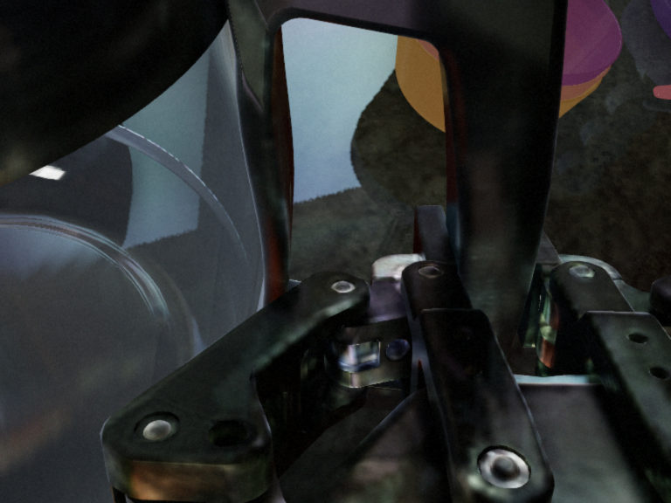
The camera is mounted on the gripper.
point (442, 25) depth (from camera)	8 cm.
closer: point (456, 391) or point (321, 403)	Point (456, 391).
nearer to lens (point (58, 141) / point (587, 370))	Point (58, 141).
